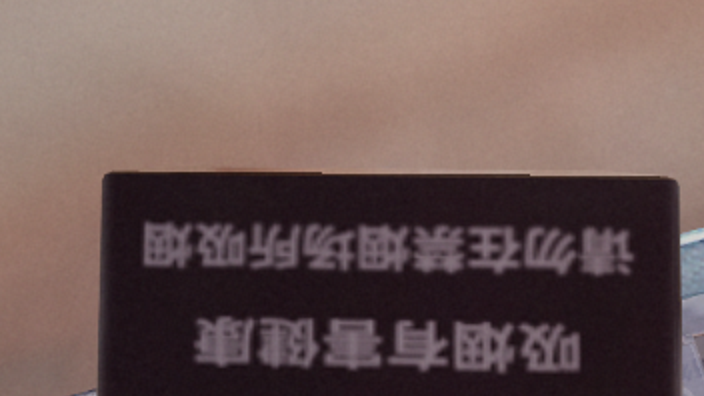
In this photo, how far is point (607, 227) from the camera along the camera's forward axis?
0.067 metres

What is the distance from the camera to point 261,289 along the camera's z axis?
0.069 m

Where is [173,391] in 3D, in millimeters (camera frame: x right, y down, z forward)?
(-17, 18, 70)

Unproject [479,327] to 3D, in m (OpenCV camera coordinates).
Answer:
(0.012, 0.012, 0.068)

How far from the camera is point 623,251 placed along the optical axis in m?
0.067

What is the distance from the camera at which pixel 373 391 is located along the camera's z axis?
6.9 cm

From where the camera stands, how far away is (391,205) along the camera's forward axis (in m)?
0.068

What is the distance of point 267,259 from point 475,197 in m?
0.021

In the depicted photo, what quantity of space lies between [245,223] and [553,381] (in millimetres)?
32

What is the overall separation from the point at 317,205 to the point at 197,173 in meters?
0.012

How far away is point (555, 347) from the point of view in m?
0.068

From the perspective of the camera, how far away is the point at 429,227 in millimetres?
68

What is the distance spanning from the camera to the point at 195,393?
0.069 metres

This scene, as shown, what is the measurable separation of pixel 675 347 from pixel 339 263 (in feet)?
0.104

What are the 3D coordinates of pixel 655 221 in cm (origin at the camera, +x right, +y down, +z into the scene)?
(2.8, 0.2, 6.7)

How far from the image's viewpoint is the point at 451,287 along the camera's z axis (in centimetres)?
6.8

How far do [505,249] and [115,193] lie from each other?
38 millimetres
